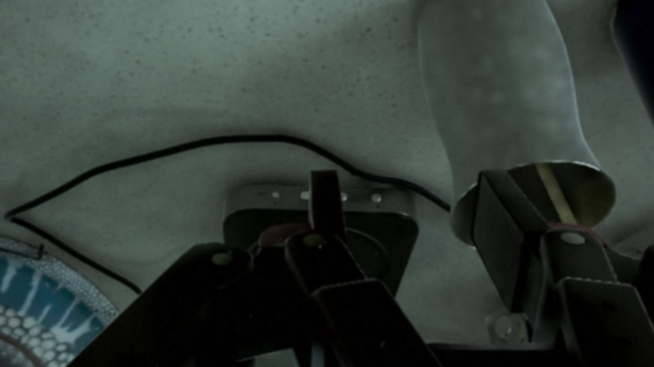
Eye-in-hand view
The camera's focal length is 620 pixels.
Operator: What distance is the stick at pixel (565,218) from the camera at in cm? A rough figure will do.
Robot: 34 centimetres
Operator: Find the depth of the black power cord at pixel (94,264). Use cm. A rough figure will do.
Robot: 63 centimetres
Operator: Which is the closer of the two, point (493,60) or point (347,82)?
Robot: Point (493,60)
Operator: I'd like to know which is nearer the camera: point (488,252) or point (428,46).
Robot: Point (488,252)
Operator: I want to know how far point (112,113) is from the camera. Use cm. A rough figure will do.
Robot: 48 centimetres
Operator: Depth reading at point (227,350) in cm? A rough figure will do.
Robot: 12 centimetres
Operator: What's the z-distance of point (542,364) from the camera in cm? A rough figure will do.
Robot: 10 centimetres
